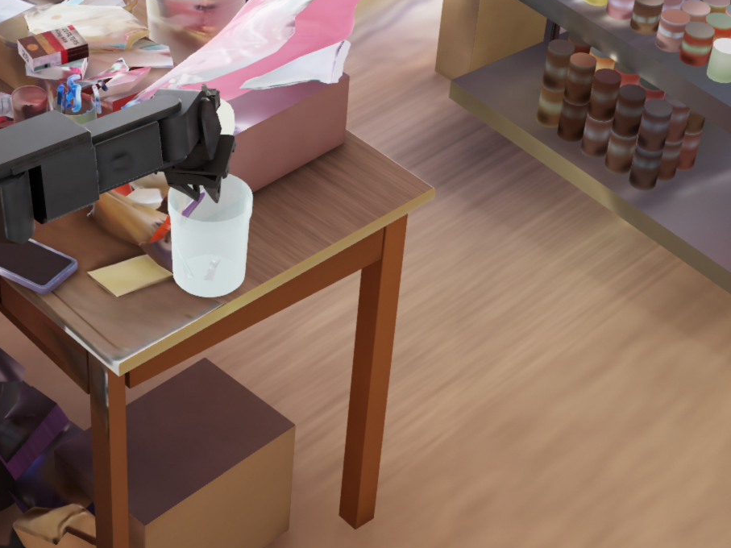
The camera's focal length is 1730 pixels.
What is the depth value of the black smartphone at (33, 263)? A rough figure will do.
around 2.4 m
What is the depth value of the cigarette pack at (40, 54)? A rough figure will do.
around 2.5 m
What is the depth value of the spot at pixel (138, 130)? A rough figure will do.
around 2.1 m
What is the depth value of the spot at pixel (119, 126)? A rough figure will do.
around 2.1 m
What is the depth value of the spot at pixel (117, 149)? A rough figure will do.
around 2.1 m
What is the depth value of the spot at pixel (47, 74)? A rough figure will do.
around 2.6 m
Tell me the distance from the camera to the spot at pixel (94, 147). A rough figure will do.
around 2.0 m
